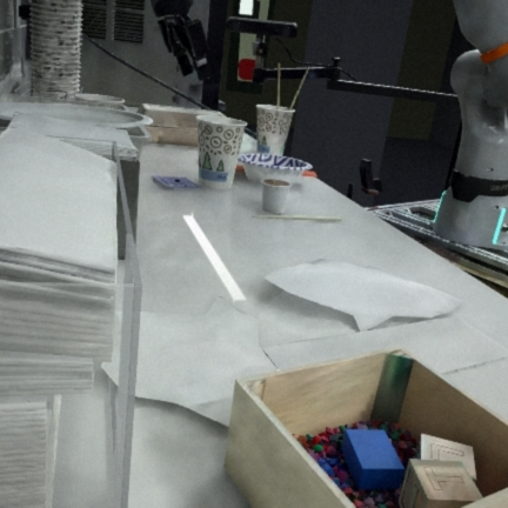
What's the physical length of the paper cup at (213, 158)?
0.136 m
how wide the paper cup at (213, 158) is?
0.072 m
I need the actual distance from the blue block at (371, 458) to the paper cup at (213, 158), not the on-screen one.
0.720 m
